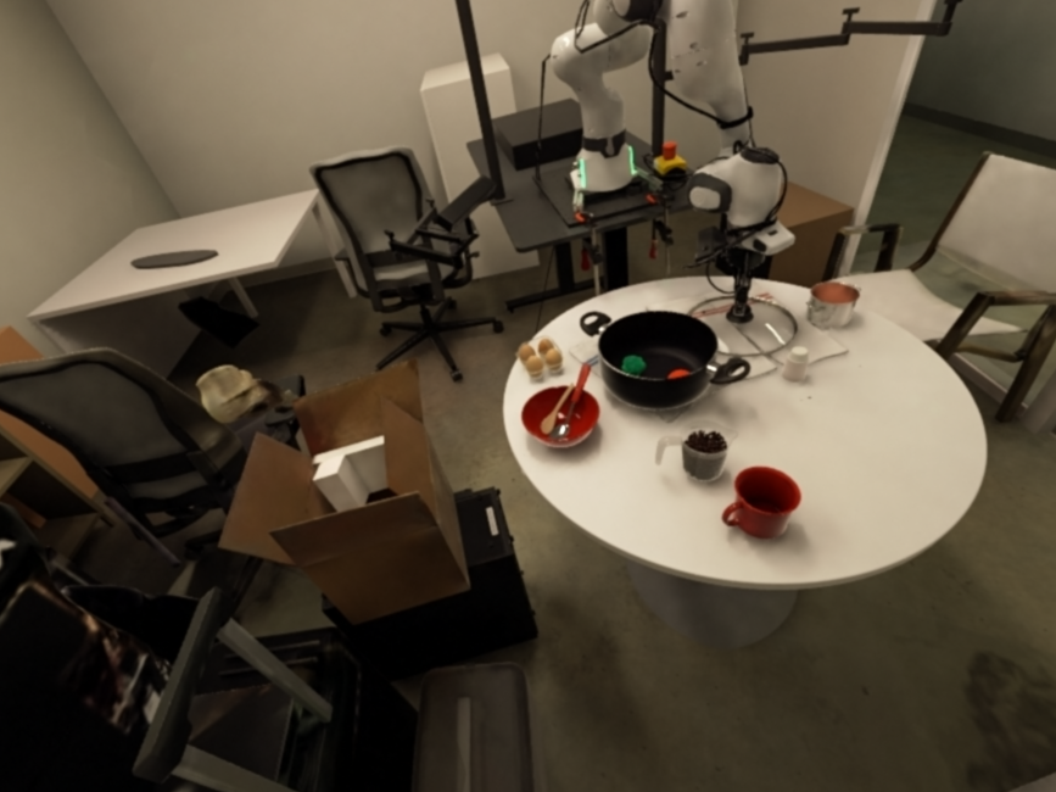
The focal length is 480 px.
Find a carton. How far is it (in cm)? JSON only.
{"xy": [370, 497], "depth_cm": 116.0}
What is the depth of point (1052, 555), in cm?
129.3
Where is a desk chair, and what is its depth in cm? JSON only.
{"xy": [90, 406], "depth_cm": 115.6}
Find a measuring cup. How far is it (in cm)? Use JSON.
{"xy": [692, 458], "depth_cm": 83.3}
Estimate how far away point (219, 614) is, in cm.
59.8
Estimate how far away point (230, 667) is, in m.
0.874
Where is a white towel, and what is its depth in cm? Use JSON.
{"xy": [817, 342], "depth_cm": 106.7}
